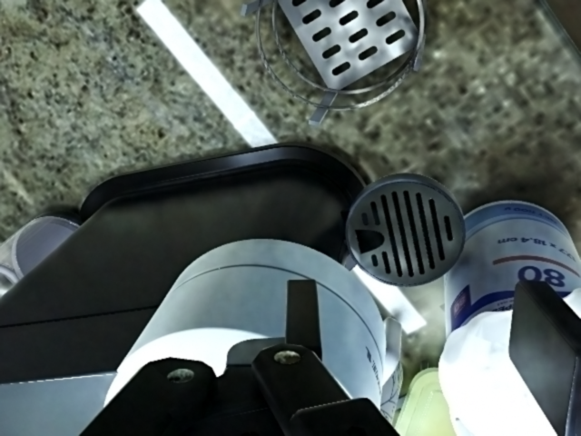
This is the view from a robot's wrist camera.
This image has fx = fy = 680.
point column 63, row 331 camera range ... 388 mm
viewer distance to the dark grey slotted disc located at column 407, row 252 ... 529 mm
the wire rack located at column 290, row 10 depth from viewpoint ... 522 mm
distance from camera to point column 572, row 92 ... 520 mm
estimated depth of point column 439, row 317 ... 622 mm
point column 160, row 415-to-point column 257, row 236 depth gap ... 343 mm
